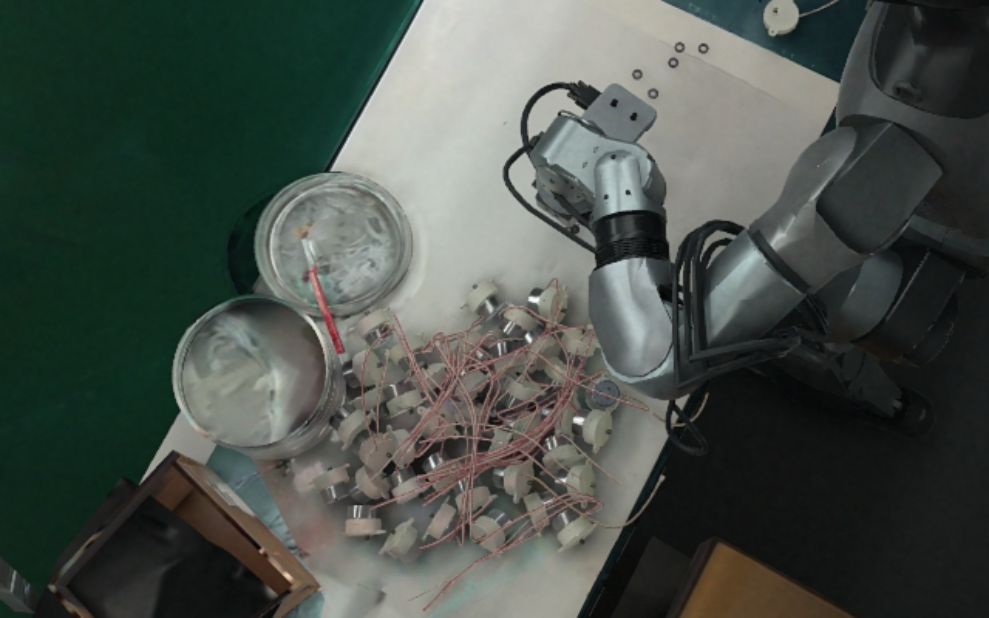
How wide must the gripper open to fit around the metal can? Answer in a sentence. The estimated width of the metal can is 0.15m.
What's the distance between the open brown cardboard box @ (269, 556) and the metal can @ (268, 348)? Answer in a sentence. distance from the open brown cardboard box @ (269, 556) to the metal can @ (268, 348) is roughly 0.18m
